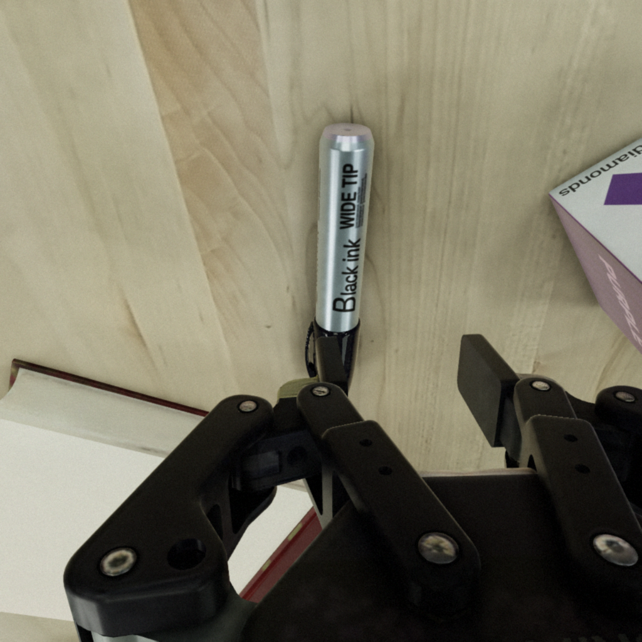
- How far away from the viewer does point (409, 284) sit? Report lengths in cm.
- I'd say 23.6 centimetres.
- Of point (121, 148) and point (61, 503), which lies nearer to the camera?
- Point (121, 148) is closest.
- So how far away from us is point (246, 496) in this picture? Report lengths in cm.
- Depth: 11.8 centimetres.
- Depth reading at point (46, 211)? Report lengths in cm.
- Its depth is about 20.4 centimetres.
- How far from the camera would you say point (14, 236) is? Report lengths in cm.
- 21.1 centimetres, roughly.
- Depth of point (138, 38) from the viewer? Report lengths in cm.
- Depth: 16.7 centimetres.
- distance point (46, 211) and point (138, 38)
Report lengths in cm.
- That's roughly 8.4 centimetres.
